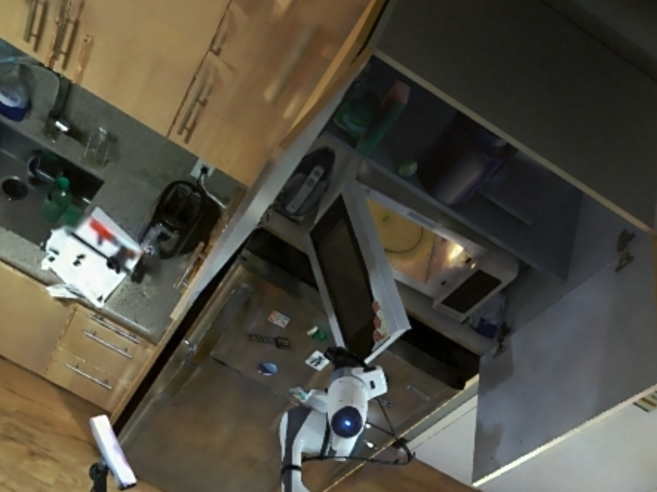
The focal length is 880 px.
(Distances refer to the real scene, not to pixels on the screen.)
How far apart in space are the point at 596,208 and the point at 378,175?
2.034 ft

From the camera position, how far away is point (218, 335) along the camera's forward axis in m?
2.600

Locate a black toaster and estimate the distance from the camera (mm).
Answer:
[160,243], 3210 mm

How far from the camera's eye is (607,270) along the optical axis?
6.958ft

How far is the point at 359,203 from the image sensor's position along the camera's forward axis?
220.0cm

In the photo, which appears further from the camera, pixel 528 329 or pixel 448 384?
pixel 448 384

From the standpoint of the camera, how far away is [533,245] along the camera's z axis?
7.613ft

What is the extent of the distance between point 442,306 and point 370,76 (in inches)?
26.27

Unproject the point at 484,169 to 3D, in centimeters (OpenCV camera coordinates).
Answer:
(38.0, -18.5, 214.5)

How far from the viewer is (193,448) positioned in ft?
10.780

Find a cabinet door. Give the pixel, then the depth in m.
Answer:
(543, 365), 2.204 m

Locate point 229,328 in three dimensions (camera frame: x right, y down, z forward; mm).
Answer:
(-299, 249, 2637)

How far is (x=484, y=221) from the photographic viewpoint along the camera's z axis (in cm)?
228.3

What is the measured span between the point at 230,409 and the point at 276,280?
0.749m

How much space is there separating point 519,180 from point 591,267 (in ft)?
0.945

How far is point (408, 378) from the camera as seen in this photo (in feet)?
8.309

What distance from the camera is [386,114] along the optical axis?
209.6 centimetres

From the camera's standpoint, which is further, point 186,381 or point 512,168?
point 186,381

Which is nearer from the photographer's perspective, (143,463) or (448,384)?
(448,384)
